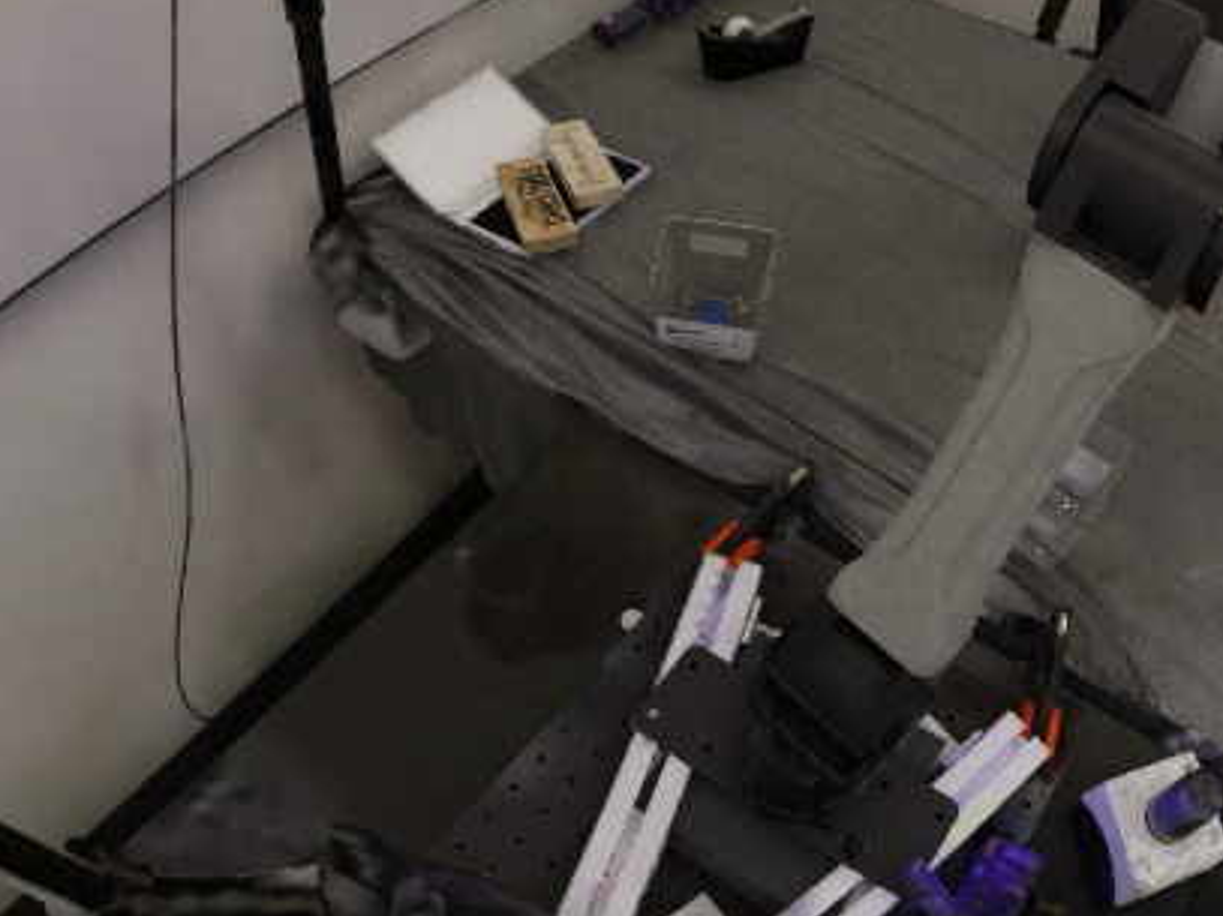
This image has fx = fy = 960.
the clear container at pixel (725, 331) width estimate (inches): 4
the clear container at pixel (725, 331) depth (from camera) (inches): 30
